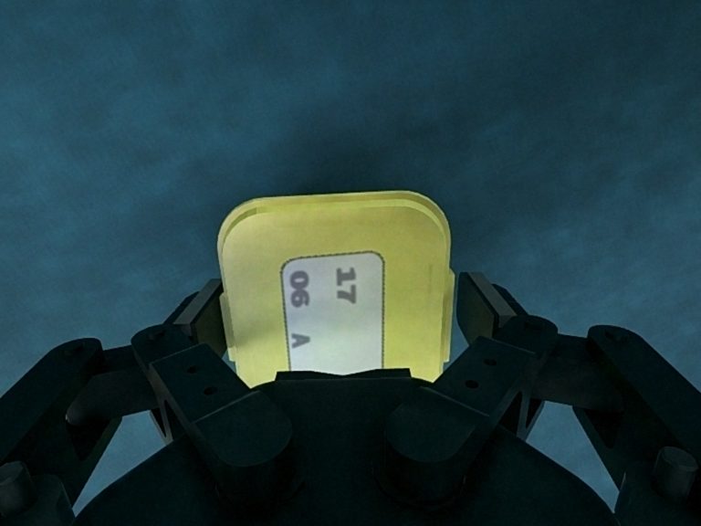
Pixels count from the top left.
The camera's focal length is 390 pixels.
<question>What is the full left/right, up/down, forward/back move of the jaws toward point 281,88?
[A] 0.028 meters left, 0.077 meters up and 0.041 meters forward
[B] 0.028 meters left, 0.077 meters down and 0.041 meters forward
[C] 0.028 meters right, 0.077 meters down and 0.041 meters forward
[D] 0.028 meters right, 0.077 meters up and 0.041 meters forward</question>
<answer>A</answer>
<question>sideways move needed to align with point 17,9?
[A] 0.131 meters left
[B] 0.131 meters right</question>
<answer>A</answer>
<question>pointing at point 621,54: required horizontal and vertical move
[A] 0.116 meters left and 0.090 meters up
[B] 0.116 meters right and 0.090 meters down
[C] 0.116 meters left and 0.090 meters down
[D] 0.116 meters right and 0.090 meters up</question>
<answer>D</answer>
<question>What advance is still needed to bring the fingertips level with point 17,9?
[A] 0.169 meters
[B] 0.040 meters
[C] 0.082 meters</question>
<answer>B</answer>
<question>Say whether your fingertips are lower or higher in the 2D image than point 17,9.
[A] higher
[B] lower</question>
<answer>B</answer>
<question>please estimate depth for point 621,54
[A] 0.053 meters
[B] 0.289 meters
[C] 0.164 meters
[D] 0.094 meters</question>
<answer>C</answer>
